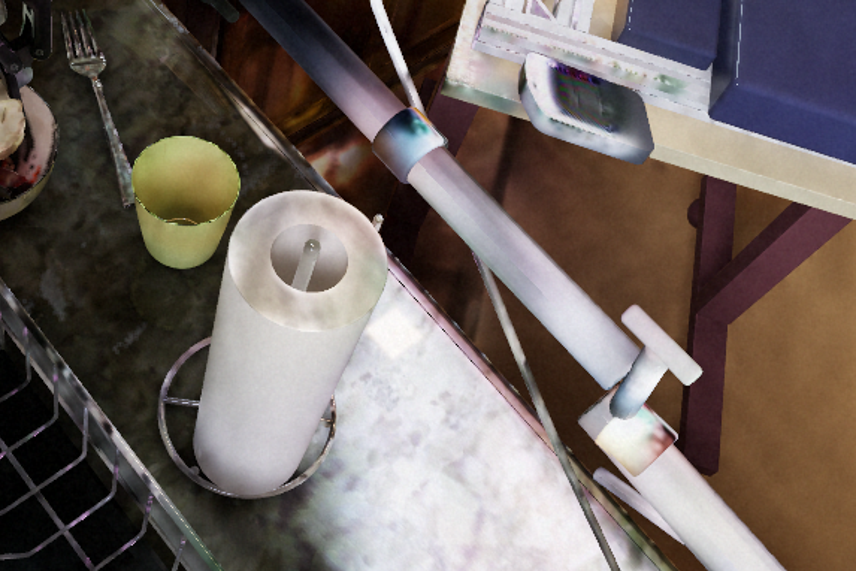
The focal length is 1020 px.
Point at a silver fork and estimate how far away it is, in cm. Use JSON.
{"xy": [97, 66], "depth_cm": 85.2}
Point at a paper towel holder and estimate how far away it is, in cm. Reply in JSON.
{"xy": [260, 413], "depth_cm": 57.2}
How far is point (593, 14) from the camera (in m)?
1.18
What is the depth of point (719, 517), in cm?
47.5
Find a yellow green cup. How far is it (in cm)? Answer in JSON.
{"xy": [197, 172], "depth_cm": 77.6}
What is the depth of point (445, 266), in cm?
193.8
